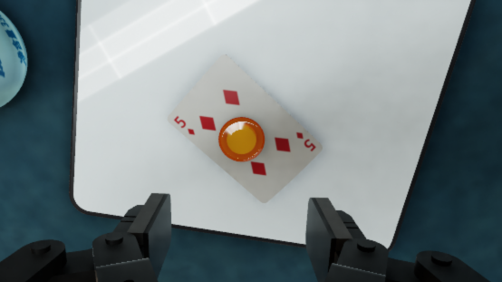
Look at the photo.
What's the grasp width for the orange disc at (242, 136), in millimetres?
28 mm, roughly.
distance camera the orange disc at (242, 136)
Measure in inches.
Maybe 10 in.
